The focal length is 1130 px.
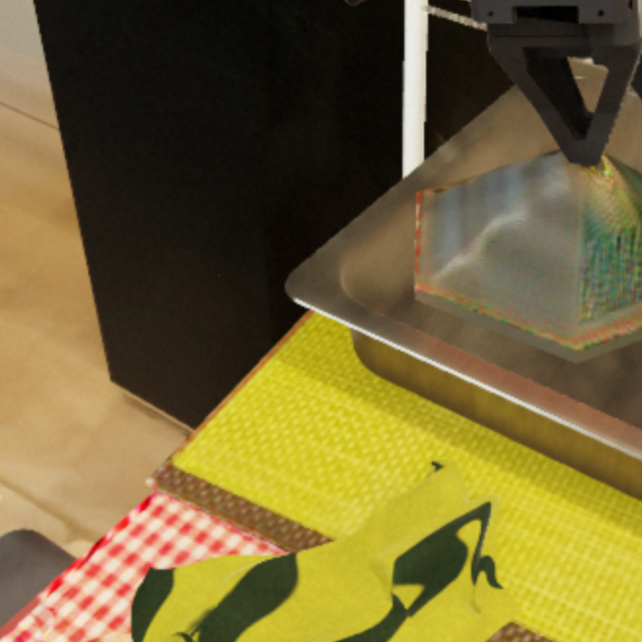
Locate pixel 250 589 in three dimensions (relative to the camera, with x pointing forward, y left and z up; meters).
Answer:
(0.522, 0.030, -0.120)

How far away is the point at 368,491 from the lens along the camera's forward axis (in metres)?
0.580

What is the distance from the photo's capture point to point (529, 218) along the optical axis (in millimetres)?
519

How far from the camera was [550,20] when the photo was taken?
17.88 inches

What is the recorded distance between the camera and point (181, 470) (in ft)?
1.966

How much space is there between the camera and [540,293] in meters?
0.512

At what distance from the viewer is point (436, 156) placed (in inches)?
27.48

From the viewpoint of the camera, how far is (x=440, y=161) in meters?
0.693

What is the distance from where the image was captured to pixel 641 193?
1.738ft

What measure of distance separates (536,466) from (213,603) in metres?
0.180

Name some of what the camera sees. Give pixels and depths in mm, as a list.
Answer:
- hexagonal ornament (556, 289): 509 mm
- placemat (267, 525): 570 mm

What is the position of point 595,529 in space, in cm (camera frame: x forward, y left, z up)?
(55.5, -13.6, -10.2)
